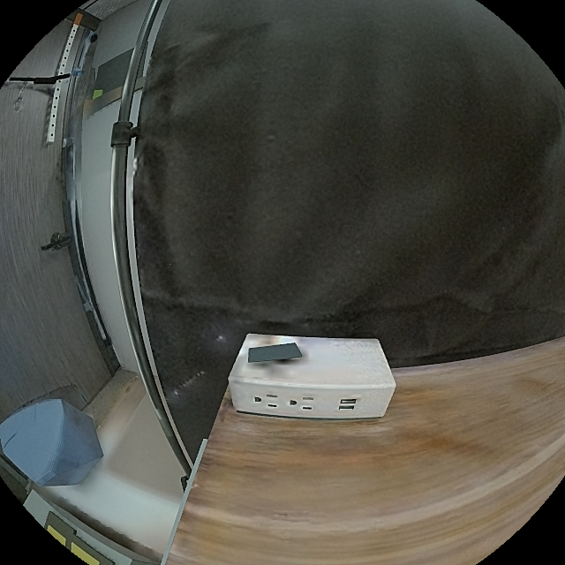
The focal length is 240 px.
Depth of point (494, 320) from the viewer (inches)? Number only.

9.4

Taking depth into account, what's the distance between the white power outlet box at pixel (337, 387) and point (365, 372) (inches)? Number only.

1.2

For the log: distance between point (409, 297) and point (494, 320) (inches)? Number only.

6.4

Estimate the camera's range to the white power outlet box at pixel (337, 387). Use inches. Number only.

6.6

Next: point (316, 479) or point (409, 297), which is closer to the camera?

point (316, 479)

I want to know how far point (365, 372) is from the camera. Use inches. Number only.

7.1

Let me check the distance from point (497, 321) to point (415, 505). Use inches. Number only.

11.0

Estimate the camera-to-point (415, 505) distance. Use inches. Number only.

3.7

